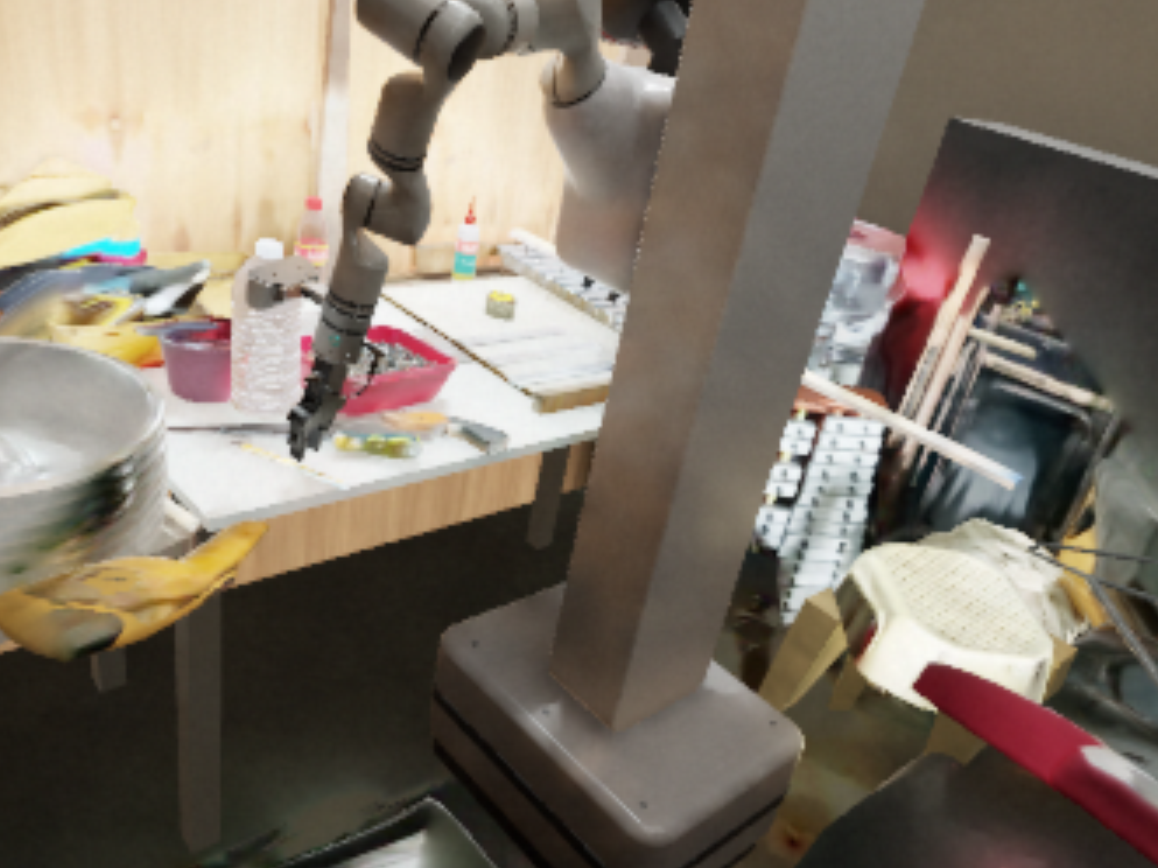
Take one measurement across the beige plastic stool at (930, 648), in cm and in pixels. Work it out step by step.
True size ≈ 45.9 cm
Opposite edges: (798, 610), (1059, 687)
Size in pixels = √((1059 - 798)² + (687 - 610)²) = 272 px
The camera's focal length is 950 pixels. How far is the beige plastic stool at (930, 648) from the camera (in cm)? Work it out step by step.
Depth = focal length · true size / size in pixels = 950 · 45.9 / 272 = 160.3 cm
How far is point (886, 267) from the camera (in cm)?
233.3
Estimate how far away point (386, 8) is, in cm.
82.5
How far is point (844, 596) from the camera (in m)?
1.65
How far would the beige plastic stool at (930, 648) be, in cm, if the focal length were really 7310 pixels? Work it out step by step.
Depth = focal length · true size / size in pixels = 7310 · 45.9 / 272 = 1233.6 cm
